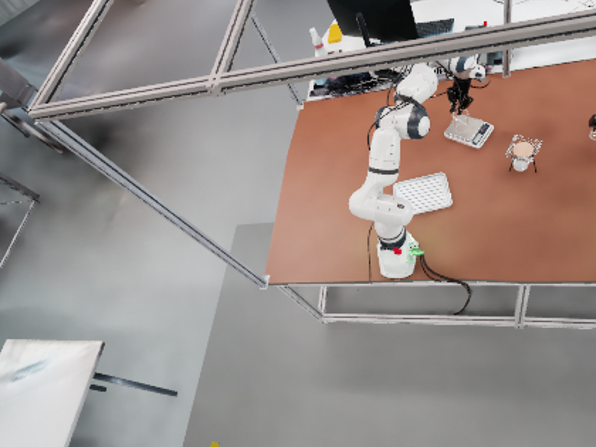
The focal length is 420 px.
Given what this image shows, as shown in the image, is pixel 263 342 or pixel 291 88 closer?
pixel 291 88

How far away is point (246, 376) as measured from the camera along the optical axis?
2658mm

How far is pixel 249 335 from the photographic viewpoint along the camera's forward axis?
9.148 feet

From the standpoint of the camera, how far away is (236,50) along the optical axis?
0.951 metres

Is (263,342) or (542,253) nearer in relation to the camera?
(542,253)

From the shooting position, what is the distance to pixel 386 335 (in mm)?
2423

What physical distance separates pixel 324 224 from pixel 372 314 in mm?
759

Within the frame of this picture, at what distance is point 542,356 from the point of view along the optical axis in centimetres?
203.9

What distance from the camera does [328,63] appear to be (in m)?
0.785

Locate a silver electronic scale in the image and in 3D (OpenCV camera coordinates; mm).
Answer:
(476, 131), at (863, -446, 1957)

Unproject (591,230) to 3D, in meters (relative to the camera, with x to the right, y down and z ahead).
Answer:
(1.173, 0.029, 1.566)

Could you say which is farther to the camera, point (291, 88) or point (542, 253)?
point (291, 88)

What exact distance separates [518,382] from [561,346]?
28.7 centimetres

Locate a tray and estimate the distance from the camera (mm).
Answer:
(426,197), 1932 mm

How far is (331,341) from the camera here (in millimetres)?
2544

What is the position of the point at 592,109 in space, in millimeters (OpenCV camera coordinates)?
(1363, -526, 1808)

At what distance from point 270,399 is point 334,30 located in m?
2.345

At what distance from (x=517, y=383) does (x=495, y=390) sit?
112 mm

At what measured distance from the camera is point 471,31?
0.684 m
